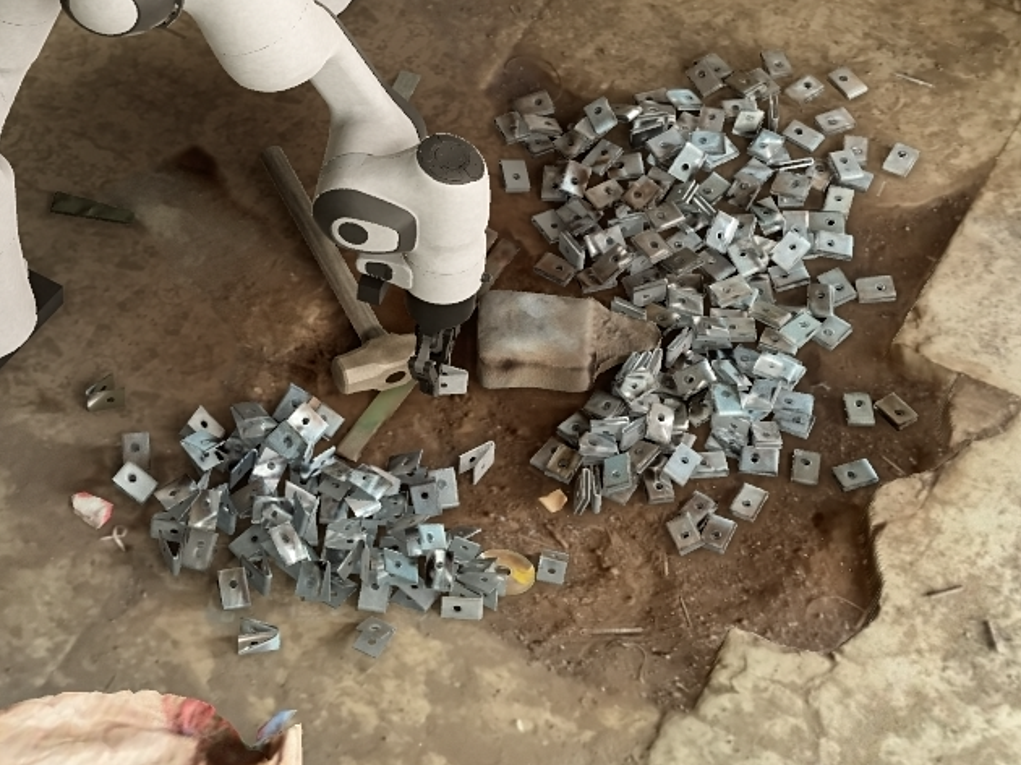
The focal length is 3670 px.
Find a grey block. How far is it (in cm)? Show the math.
Position in the image: (535, 339)
Edges: (566, 392), (570, 296)
Span in the image = √((570 - 566)² + (392 - 296)²) = 96 px
Actual span ≈ 11.1 cm
Depth = focal length × actual span / span in the image = 3670 × 11.1 / 96 = 424.3 cm
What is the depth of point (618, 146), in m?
4.259
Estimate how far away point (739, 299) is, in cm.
413.2
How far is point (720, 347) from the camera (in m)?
4.084
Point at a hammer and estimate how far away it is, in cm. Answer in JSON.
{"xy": [383, 347], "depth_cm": 401.8}
